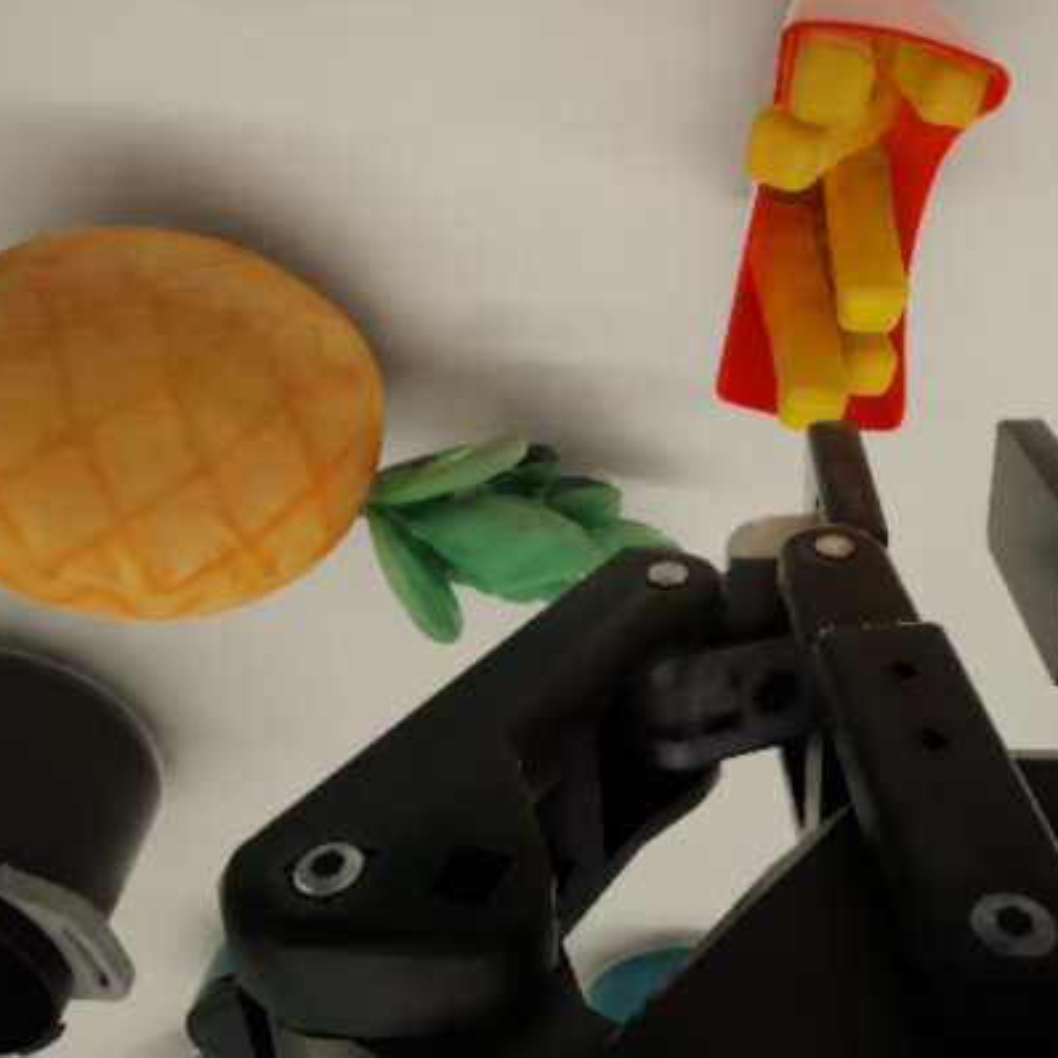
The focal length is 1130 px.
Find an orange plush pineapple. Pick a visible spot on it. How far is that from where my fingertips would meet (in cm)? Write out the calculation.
Where the fingertips would meet: at (917, 483), depth ≈ 17.0 cm
Orange plush pineapple: at (198, 434), depth ≈ 22.3 cm
Ahead = object depth − fingertip depth = 22.3 − 17.0 = 5.3 cm
Right of the fingertips ≈ -13.1 cm
Down from the fingertips ≈ -0.7 cm
Distance = √(ahead² + right² + down²) = √(5.3² + (-13.1)² + (-0.7)²) = 14.1 cm
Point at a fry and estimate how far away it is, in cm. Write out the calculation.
Position in the image: (820, 91)
Edges: (794, 72), (871, 83)
Size in pixels = √((871 − 794)² + (83 − 72)²) = 78 px
Actual size ≈ 1.2 cm
Distance from the camera = focal length × actual size / size in pixels = 1130 × 1.2 / 78 = 17.4 cm
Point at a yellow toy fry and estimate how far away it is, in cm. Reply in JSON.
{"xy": [859, 307], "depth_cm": 20.3}
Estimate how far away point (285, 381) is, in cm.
23.6
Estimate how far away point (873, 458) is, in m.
0.310
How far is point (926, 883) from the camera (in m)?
0.073
